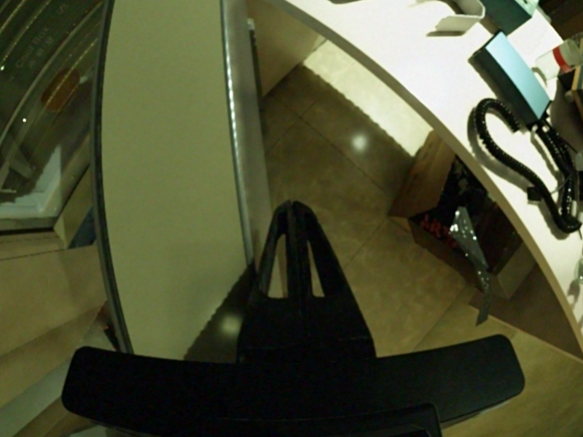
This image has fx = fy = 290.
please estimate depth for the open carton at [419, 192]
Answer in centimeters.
105.2 cm

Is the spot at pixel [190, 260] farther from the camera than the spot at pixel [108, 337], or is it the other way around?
the spot at pixel [108, 337]

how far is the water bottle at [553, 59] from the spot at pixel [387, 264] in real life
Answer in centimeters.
107.6 cm

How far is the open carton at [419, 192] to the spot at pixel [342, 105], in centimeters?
54.3 cm

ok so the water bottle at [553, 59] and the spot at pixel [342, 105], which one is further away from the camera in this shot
the spot at pixel [342, 105]

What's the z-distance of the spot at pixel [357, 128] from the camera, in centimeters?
126.3 cm

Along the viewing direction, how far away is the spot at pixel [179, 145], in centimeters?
9.7 cm

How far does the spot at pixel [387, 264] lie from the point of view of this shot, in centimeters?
127.4 cm

